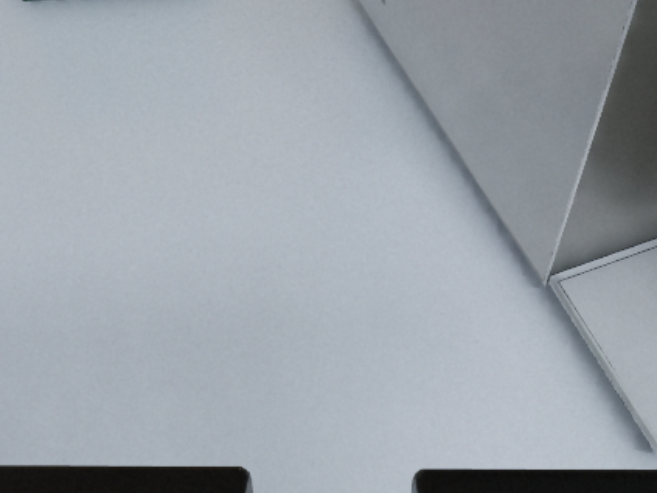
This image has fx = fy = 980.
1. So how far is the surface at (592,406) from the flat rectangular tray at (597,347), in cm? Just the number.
2.8
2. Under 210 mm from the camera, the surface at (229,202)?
No
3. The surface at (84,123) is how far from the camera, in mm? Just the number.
548
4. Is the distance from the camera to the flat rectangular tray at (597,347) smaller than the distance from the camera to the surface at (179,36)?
Yes
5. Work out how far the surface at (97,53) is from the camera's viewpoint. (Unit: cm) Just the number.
58.1
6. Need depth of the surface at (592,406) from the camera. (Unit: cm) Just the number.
44.7
